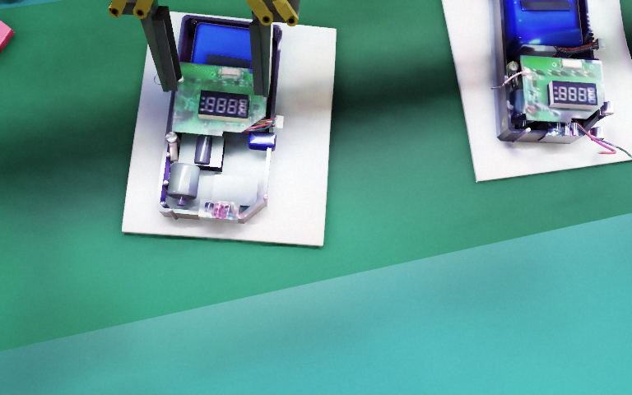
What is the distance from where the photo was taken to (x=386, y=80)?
58.2cm

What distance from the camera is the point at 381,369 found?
0.52m

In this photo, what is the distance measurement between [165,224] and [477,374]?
332mm

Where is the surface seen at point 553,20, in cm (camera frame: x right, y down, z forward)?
(25.0, -18.6, 57.3)

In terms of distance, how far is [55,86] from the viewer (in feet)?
1.79

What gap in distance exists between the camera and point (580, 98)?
1.752 ft

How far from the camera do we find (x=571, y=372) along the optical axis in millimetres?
533

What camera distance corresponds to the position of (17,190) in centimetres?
52.1

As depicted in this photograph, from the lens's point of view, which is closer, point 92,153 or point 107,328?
point 107,328

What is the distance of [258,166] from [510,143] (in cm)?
26.5

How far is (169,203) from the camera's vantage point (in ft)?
1.71

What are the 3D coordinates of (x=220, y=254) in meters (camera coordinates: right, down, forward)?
(-0.092, 0.055, 0.526)

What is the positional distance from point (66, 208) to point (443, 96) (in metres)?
0.40

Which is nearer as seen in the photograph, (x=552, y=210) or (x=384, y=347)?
(x=384, y=347)

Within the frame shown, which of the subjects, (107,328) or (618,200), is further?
(618,200)

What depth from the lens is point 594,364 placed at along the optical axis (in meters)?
0.54

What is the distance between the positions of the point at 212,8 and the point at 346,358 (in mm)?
385
